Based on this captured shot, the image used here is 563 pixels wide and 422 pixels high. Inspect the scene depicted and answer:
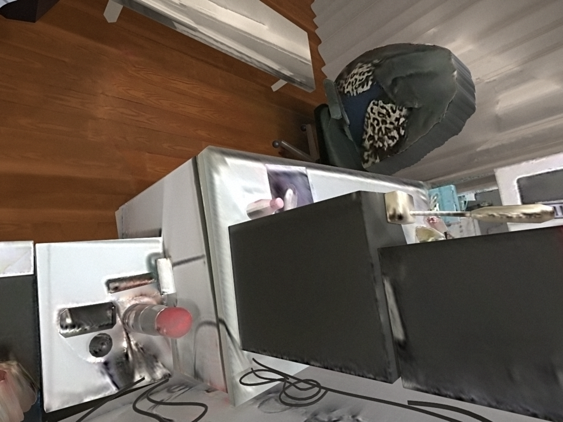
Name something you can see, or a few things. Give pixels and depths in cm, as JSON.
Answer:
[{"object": "bottle", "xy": [136, 316], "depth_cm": 73.5}]

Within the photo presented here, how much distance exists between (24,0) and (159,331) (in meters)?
1.299

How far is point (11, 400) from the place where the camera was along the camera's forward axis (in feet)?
1.917

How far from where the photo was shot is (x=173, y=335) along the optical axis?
62.9cm

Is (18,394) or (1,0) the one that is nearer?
(18,394)

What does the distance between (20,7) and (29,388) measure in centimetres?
129.9

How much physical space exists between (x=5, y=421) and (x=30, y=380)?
0.141 metres

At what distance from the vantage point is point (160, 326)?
0.642 meters

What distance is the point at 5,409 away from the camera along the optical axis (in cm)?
56.2

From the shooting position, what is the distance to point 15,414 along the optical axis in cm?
58.5

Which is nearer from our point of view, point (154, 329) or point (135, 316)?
point (154, 329)

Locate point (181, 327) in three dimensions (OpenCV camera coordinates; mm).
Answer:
(-215, 251, 632)

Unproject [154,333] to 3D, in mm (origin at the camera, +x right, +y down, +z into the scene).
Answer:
(-300, 288, 692)

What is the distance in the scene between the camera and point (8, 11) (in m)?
1.090

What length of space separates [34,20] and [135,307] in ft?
4.042

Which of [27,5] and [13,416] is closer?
[13,416]

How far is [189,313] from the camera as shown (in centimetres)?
65.8

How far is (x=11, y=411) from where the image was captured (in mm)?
577
